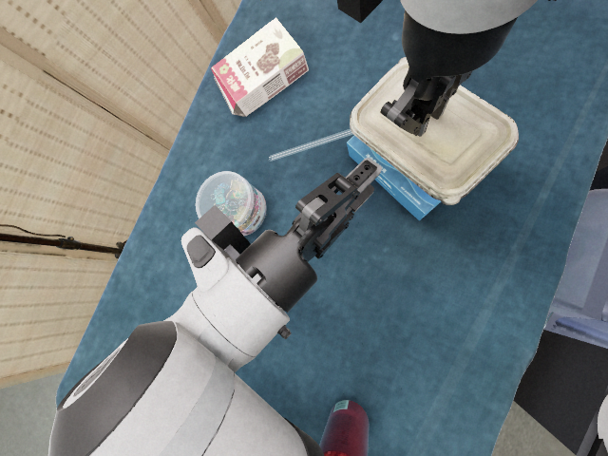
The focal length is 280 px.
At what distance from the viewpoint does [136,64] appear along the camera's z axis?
93.4cm

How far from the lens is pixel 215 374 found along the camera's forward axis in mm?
179

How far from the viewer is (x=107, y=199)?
1062 millimetres

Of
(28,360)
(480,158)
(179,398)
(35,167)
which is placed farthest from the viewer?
(28,360)

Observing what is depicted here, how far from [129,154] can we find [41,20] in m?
0.439

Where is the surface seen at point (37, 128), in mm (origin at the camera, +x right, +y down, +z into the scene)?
(-760, -282, 803)

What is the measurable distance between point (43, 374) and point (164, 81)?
1166 millimetres

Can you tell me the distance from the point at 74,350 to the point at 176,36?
1.250 m

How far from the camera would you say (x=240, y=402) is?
17.9 cm

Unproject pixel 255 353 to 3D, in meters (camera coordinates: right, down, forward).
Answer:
(-0.045, 0.114, 0.257)

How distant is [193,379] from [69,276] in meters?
1.172

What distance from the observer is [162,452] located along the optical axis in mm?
141

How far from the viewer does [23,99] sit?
755 millimetres

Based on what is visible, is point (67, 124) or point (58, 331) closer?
point (67, 124)

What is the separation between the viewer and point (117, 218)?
1.124 meters

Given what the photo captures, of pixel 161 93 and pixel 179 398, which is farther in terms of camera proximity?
pixel 161 93

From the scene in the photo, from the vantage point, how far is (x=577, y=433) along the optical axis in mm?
366

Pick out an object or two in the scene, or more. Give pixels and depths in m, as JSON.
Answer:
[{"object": "light stand", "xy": [8, 237], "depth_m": 0.680}, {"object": "clear straw", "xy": [339, 136], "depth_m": 0.490}, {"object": "clear tub", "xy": [256, 220], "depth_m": 0.480}]
